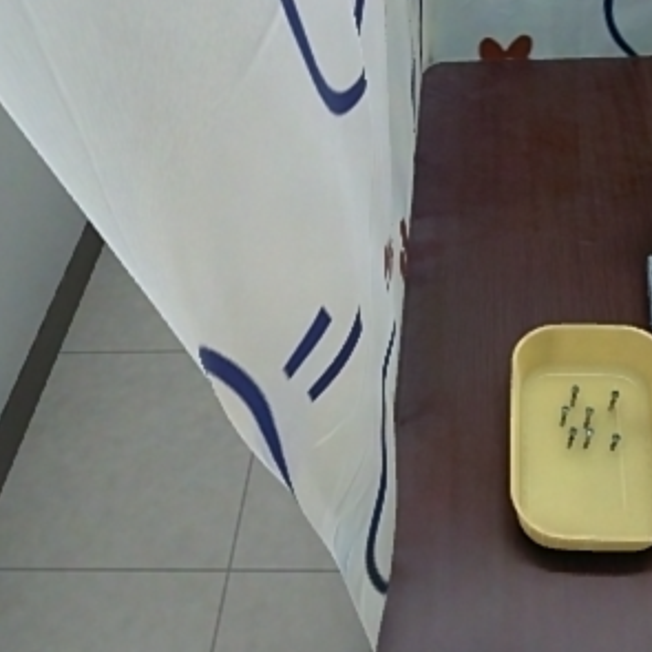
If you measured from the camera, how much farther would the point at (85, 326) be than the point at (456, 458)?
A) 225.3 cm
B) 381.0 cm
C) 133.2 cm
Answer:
C)
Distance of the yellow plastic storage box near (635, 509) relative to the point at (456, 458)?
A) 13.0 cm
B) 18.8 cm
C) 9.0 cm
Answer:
B)
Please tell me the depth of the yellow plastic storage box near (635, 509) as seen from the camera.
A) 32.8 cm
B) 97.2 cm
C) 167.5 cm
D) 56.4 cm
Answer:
D)
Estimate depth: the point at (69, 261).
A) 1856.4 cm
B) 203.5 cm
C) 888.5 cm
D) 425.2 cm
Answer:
B)
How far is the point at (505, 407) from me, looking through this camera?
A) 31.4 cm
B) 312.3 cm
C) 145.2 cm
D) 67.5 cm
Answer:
D)
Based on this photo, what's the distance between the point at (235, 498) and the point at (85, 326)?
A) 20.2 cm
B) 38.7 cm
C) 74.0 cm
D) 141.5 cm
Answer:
C)
